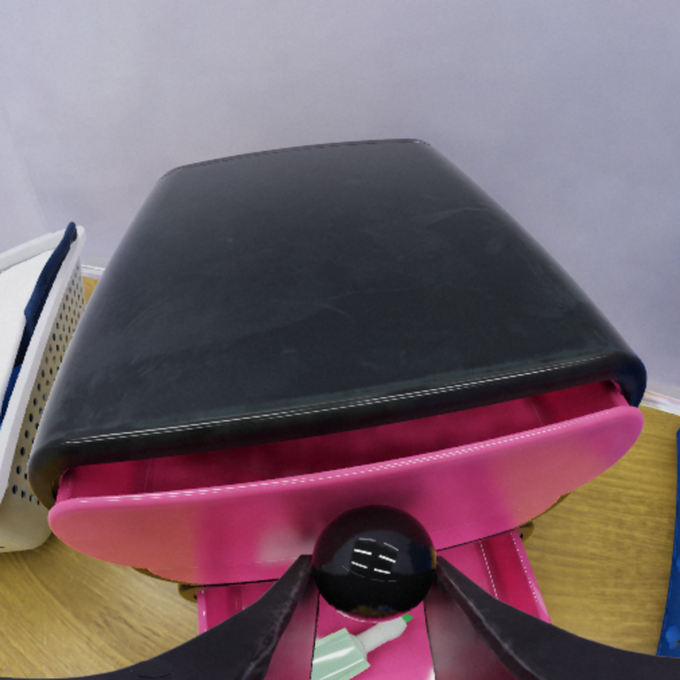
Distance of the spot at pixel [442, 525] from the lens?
11.3 centimetres.
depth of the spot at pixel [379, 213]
14.6 centimetres.
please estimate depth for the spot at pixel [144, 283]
12.3 centimetres.
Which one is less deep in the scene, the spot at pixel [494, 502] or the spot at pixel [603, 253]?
The spot at pixel [494, 502].
